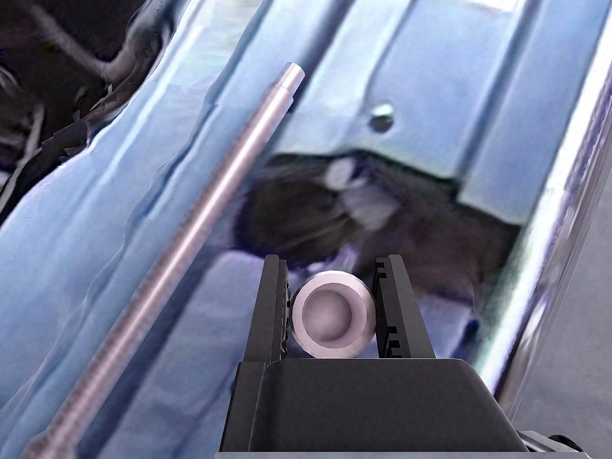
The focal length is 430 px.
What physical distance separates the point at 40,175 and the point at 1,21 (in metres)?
0.200

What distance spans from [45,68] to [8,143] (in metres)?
0.069

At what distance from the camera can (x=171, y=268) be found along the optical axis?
209mm

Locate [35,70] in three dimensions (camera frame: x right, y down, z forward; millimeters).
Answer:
(-218, -128, 354)

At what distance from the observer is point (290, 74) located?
0.764 ft

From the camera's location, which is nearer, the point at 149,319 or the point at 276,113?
the point at 149,319

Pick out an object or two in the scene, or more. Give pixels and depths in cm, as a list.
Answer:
- silver extension bar (76, 412): 19.5 cm
- silver socket (319, 327): 13.7 cm

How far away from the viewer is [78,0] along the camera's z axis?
0.363 metres

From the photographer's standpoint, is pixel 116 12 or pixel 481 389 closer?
pixel 481 389

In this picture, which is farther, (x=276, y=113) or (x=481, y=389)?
(x=276, y=113)

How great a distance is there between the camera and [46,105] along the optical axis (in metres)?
0.371

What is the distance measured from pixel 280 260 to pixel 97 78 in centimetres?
32.4

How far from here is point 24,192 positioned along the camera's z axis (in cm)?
26.3

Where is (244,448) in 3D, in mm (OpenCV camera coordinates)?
(-11, 38, 74)

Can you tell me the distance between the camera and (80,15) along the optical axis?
0.365m

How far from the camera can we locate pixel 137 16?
12.06 inches

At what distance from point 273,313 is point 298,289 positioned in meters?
0.017

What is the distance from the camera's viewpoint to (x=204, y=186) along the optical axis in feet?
0.721
